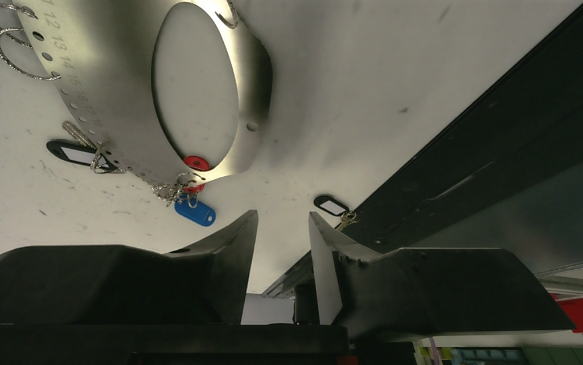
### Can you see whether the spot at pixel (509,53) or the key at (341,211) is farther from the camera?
the key at (341,211)

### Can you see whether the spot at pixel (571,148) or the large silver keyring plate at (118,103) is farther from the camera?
the spot at pixel (571,148)

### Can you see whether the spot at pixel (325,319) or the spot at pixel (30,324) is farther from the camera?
the spot at pixel (325,319)

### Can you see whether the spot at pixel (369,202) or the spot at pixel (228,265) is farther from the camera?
the spot at pixel (369,202)

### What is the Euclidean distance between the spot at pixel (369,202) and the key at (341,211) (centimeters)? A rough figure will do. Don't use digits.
three centimetres

